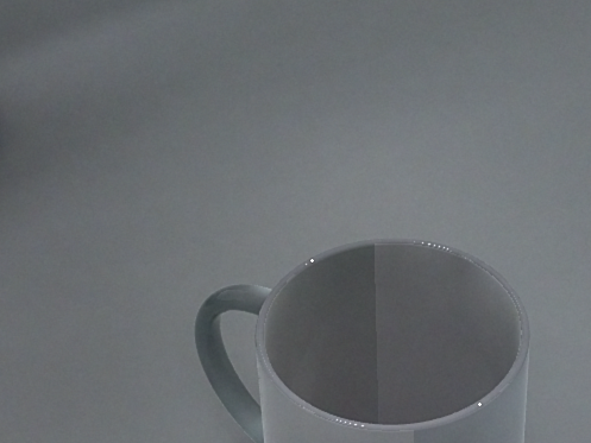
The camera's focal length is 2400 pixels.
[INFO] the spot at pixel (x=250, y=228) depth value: 34.8 inches
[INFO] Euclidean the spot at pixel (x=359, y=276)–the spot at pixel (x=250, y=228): 5.9 inches
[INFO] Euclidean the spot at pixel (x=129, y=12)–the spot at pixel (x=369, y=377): 10.6 inches
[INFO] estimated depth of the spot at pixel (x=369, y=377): 30.3 inches
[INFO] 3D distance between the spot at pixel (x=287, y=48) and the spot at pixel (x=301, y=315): 9.7 inches
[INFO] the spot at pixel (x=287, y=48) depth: 37.9 inches
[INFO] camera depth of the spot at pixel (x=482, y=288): 28.6 inches
